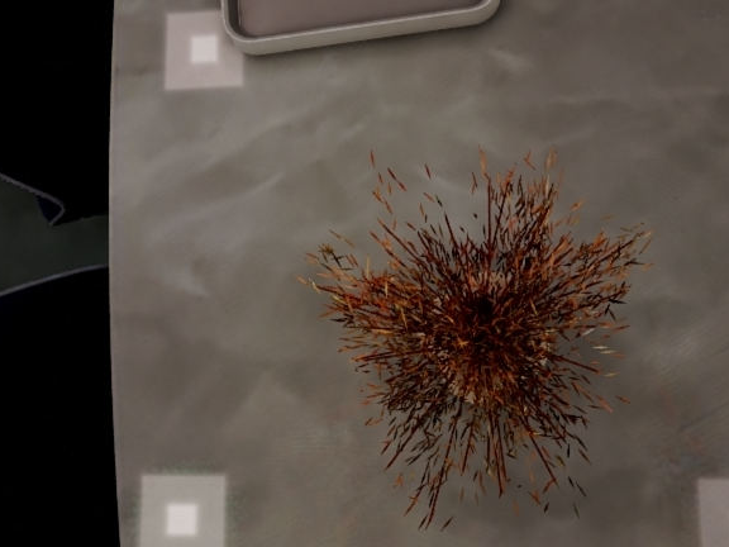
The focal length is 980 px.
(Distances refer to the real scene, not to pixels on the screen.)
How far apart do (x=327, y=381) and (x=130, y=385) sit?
190 millimetres

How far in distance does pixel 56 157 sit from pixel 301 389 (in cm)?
50.9

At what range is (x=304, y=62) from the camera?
3.123ft

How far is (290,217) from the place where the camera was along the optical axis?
928 millimetres

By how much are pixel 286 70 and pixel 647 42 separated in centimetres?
34.2

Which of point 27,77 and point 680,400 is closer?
point 680,400

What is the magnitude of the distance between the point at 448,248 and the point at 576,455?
0.216 meters

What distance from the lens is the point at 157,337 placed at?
929mm

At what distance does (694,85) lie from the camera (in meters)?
0.887

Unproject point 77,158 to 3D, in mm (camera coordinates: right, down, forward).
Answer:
(-362, -145, 1234)

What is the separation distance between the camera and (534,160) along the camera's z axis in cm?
89.9

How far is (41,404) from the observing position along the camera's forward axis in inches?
40.02

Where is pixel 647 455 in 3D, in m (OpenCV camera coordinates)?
(0.244, 0.156, 0.840)

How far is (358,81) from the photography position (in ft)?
3.082

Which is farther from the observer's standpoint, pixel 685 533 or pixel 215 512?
pixel 215 512

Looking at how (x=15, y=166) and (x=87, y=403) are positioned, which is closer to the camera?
(x=15, y=166)

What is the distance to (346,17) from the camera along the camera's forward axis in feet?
3.067

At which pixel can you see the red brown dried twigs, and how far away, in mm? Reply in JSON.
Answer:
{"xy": [479, 338], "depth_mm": 799}
